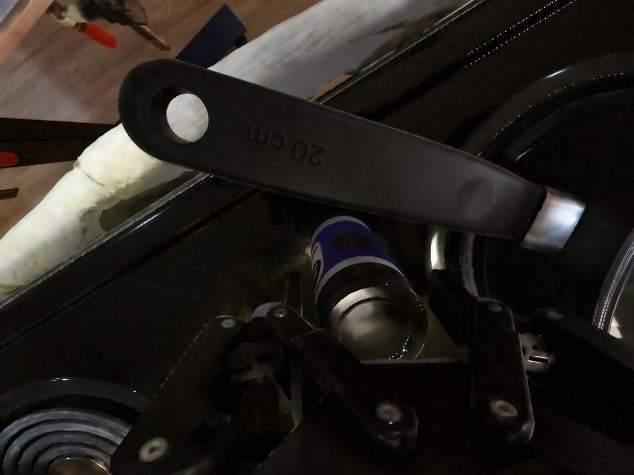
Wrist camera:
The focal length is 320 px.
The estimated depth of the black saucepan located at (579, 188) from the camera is 15.0 centimeters.
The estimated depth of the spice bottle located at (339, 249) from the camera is 16.2 centimeters.
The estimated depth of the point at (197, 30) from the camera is 97.6 centimeters.
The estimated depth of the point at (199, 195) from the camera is 21.0 centimeters.
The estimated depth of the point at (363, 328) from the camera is 12.7 centimeters.
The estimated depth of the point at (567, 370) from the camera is 11.8 centimeters.
